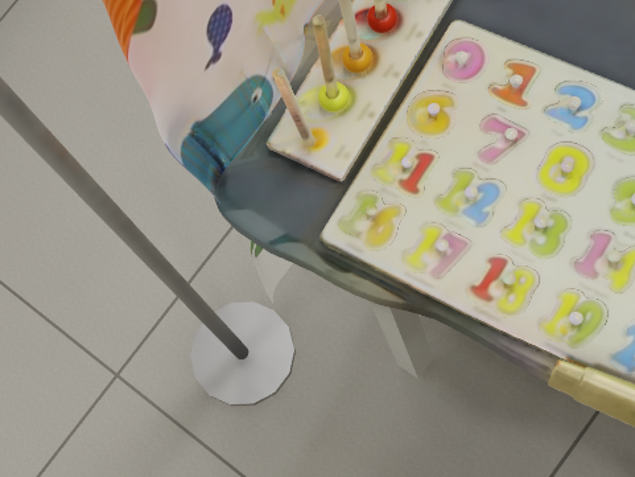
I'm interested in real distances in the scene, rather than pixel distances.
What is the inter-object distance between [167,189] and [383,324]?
1.761 feet

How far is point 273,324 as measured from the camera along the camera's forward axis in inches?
69.01

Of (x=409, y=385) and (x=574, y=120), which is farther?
(x=409, y=385)

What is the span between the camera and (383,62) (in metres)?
1.037

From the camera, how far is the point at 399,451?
65.87 inches

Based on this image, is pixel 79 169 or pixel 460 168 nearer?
pixel 460 168

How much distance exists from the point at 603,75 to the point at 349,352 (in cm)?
80.8

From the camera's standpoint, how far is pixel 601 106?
994 mm

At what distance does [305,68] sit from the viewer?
41.75 inches

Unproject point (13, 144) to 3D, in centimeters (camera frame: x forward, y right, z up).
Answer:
(194.7, -51.5, 16.0)

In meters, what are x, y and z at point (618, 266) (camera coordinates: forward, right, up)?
(0.947, 0.236, -0.022)

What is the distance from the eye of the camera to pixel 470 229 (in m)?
0.978

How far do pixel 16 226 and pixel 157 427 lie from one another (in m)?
0.426

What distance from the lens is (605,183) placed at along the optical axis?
97.2cm

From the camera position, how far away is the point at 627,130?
0.982 meters

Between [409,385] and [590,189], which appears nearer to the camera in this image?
[590,189]

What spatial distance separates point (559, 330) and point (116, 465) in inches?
38.24
